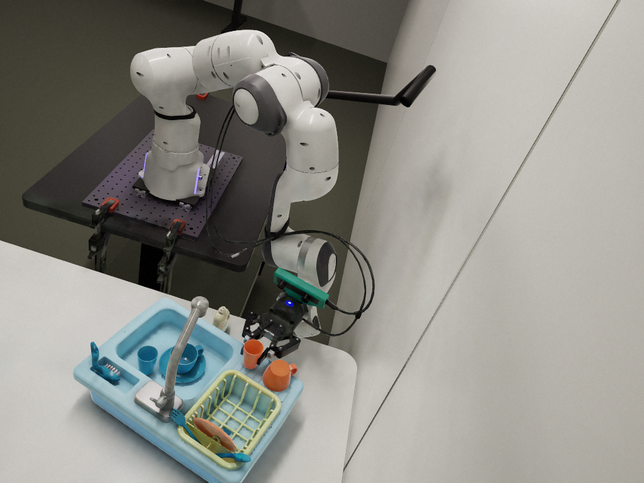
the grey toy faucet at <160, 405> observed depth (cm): 91
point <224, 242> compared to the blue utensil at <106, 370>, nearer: blue utensil at <106, 370>
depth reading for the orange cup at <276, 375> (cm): 103
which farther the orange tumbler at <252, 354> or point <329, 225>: point <329, 225>
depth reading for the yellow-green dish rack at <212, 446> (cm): 94
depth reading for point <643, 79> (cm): 42
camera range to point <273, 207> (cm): 115
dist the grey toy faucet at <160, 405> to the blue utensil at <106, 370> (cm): 17
